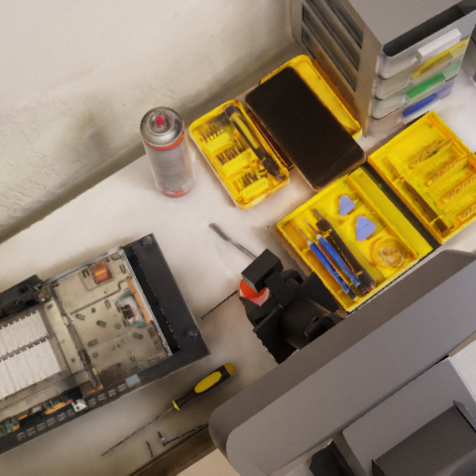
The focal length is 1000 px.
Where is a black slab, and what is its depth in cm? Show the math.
Position in the image: (279, 99)
Opposite edges: (280, 147), (329, 109)
Span in pixels = √((329 − 280)² + (147 − 109)²) = 62 px
Physical span ≈ 8.3 cm
Distance = focal length × physical span ÷ span in pixels = 1000 × 8.3 ÷ 62 = 133.9 cm
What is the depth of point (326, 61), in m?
1.34
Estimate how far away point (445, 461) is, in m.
0.51
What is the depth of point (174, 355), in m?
1.23
